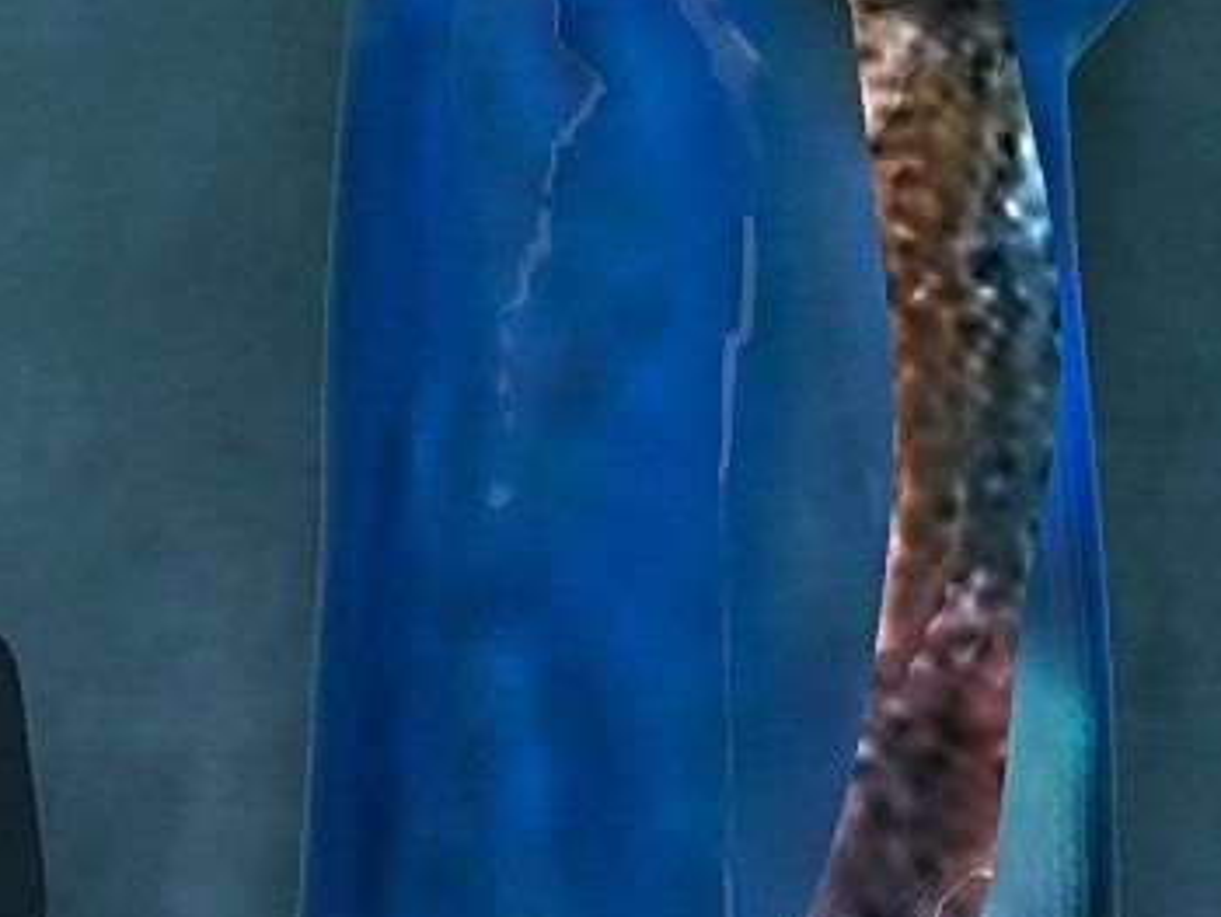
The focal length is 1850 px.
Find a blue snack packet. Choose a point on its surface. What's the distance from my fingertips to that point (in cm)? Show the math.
Where the fingertips would meet: at (744, 757), depth ≈ 10.6 cm
Blue snack packet: at (807, 667), depth ≈ 10.2 cm
Forward = object depth − fingertip depth = 10.2 − 10.6 = -0.4 cm
Right of the fingertips ≈ 0.4 cm
Down from the fingertips ≈ -0.6 cm
Distance = √(forward² + right² + down²) = √((-0.4)² + 0.4² + (-0.6)²) = 0.8 cm
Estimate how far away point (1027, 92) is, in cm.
12.2
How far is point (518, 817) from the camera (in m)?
0.10
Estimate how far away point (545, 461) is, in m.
0.11
